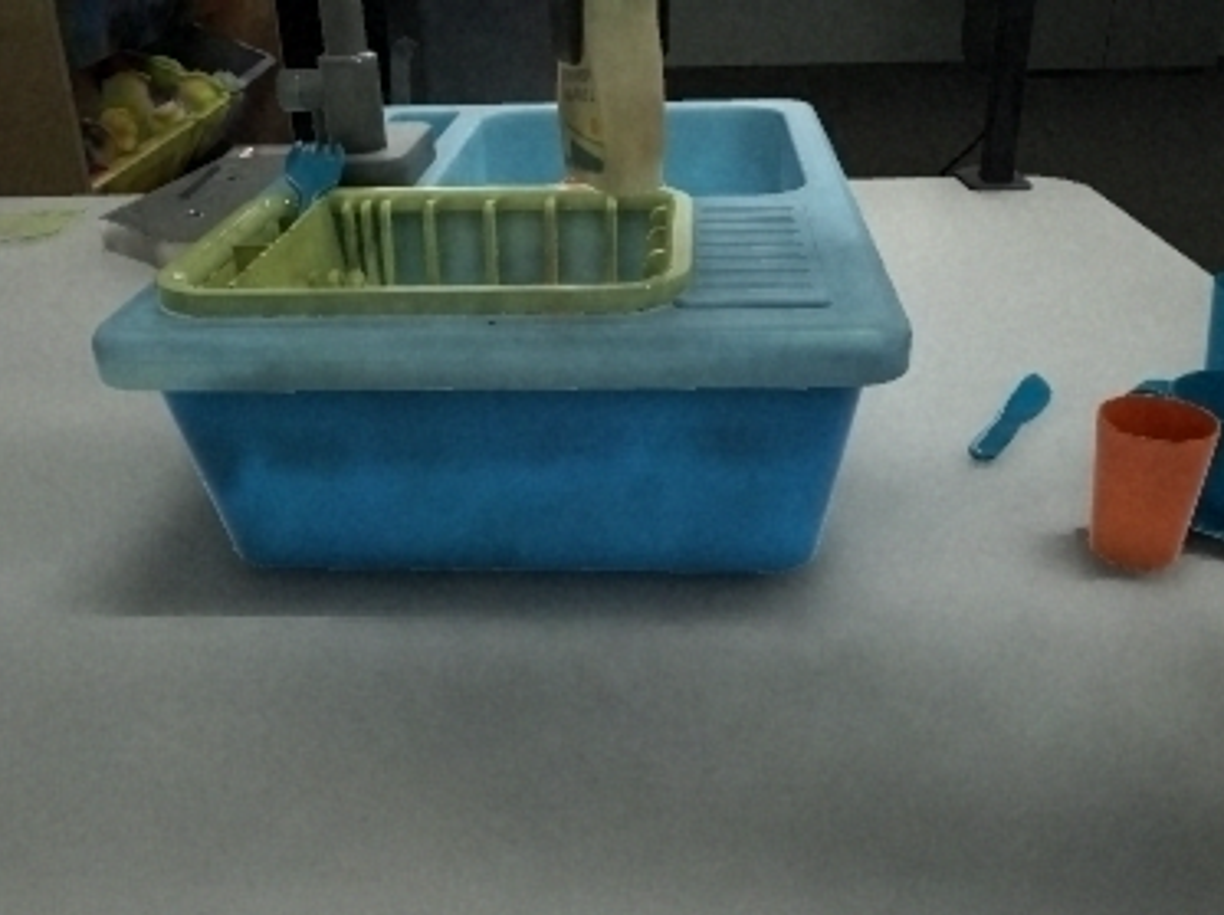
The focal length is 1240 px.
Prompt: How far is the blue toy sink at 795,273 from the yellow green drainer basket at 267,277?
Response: roughly 18.7 cm

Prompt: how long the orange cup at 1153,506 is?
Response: roughly 6.4 cm

